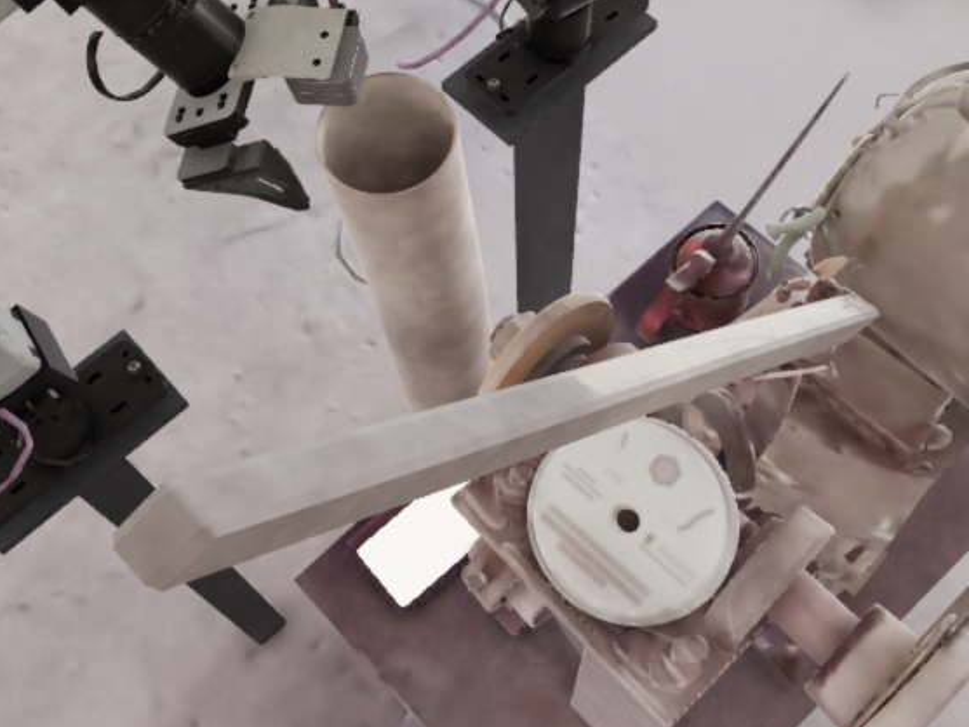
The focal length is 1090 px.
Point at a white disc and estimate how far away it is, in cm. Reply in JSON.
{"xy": [660, 553], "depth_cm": 59.7}
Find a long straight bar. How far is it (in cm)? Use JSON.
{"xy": [192, 519], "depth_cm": 26.1}
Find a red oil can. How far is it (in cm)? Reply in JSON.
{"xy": [717, 266], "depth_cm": 91.5}
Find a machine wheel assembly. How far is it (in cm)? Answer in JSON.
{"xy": [848, 666], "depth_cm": 55.7}
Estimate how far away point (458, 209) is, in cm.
88.4
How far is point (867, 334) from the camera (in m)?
0.780
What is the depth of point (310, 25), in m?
0.647
